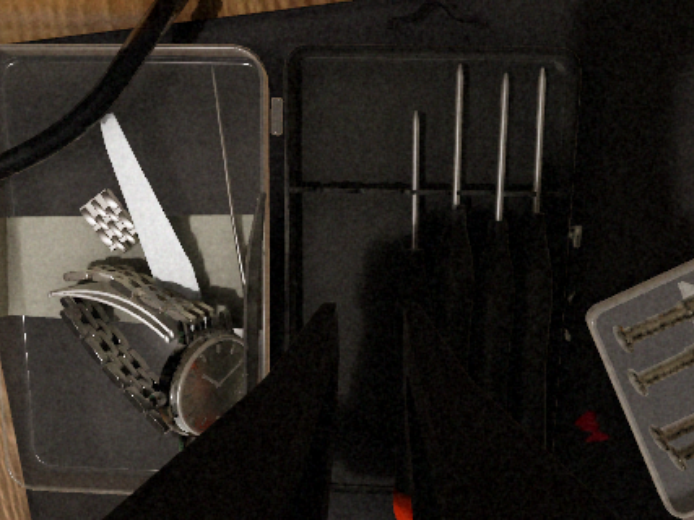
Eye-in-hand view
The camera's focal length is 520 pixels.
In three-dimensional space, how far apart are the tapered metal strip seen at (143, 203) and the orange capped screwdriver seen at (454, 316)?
~87 mm

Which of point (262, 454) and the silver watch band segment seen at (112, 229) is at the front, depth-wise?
I'd say point (262, 454).

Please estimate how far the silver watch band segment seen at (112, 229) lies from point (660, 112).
Best guess: 151 mm.

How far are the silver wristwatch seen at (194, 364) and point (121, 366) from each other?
Around 30 mm, point to point.

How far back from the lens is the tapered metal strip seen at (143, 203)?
The depth is 139 mm.

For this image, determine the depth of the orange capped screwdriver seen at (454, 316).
Somewhere near 133 mm.

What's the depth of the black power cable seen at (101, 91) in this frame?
Its depth is about 127 mm.

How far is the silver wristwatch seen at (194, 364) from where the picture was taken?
129 mm, roughly.

